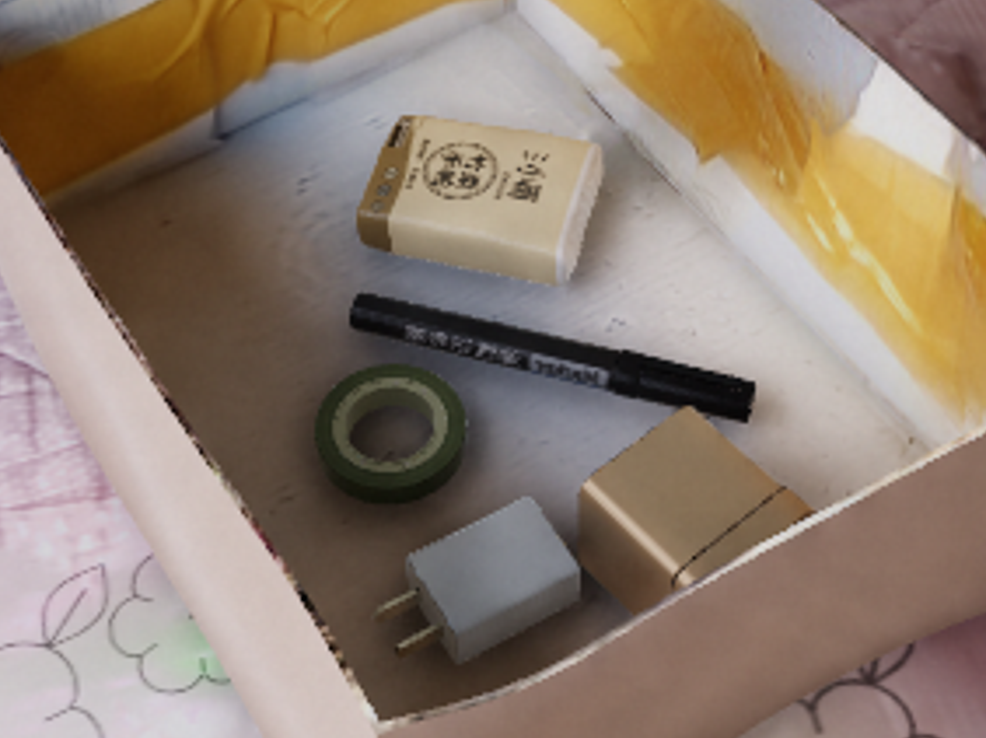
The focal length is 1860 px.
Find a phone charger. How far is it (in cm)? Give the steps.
Location: (487, 606)
Edge pixels: (447, 537), (500, 639)
Size in pixels = √((500 − 447)² + (639 − 537)²) = 115 px
Physical size ≈ 3.3 cm
Depth = focal length × physical size / size in pixels = 1860 × 3.3 / 115 = 53.4 cm
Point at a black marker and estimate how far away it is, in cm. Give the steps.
Location: (449, 327)
Edge pixels: (349, 308), (615, 371)
Size in pixels = √((615 − 349)² + (371 − 308)²) = 273 px
Physical size ≈ 9.1 cm
Depth = focal length × physical size / size in pixels = 1860 × 9.1 / 273 = 62.0 cm
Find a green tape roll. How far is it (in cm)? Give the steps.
Location: (368, 389)
Edge pixels: (315, 433), (468, 433)
Size in pixels = 468 − 315 = 153 px
Physical size ≈ 4.8 cm
Depth = focal length × physical size / size in pixels = 1860 × 4.8 / 153 = 58.4 cm
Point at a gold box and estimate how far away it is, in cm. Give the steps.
Location: (697, 470)
Edge pixels: (587, 573), (730, 443)
Size in pixels = √((730 − 587)² + (573 − 443)²) = 193 px
Physical size ≈ 6.0 cm
Depth = focal length × physical size / size in pixels = 1860 × 6.0 / 193 = 57.8 cm
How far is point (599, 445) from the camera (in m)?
0.596
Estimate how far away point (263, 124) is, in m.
0.692
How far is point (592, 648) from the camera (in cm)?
41.3
